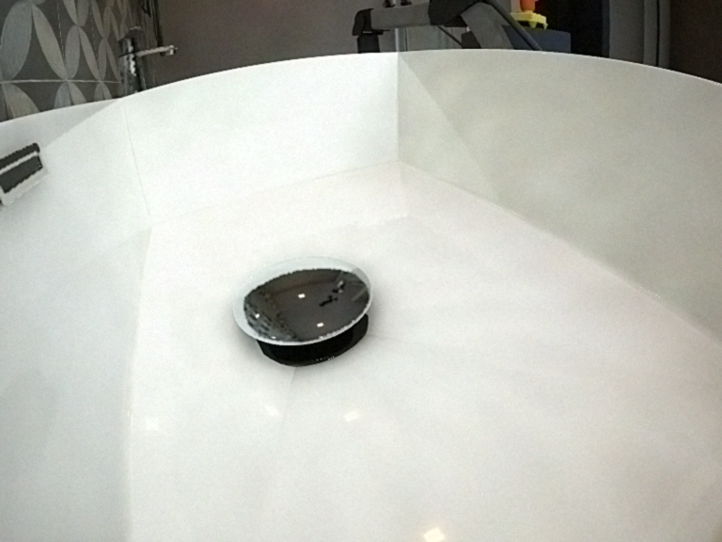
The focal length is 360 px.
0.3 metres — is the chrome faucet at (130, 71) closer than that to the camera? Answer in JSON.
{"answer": false}

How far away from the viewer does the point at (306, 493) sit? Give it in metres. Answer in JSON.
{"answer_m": 0.098}

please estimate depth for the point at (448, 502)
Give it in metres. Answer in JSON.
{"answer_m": 0.091}

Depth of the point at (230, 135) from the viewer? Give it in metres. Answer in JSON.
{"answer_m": 0.324}

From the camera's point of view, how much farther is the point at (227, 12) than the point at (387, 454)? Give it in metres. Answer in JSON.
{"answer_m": 1.399}

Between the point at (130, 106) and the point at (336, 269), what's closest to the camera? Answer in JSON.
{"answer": "point at (336, 269)"}

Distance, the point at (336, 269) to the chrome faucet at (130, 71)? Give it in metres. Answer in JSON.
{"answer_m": 0.763}

